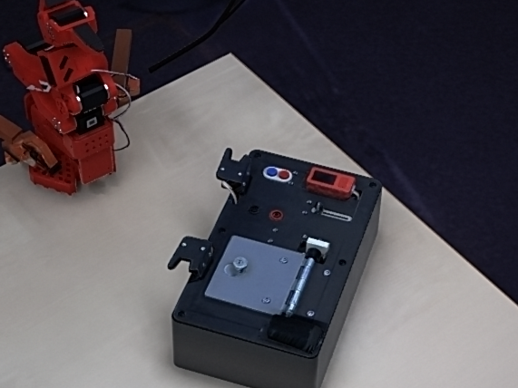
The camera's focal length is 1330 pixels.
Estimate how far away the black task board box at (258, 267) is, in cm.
143.9
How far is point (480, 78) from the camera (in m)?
2.793
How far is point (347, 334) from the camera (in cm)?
142.3
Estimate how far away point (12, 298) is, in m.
1.442
